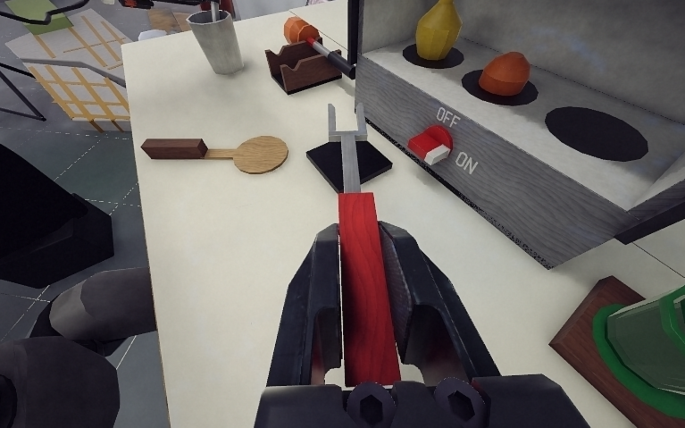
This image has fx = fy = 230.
I wonder if the yellow vase near (x=438, y=34) is further away from the camera than the large beaker near (x=643, y=348). Answer yes or no.
=> Yes.
How far is the spot at (x=460, y=134) from me, looking through this camera? A rough figure will do.
=> 21 centimeters.
Tell me the distance between the camera and the fork near (x=363, y=294). A rough figure will do.
=> 8 centimeters.
What margin of depth does the gray tapered container near (x=220, y=34) have over the spot at (x=239, y=242)? A rough figure will do.
=> 14 centimeters.
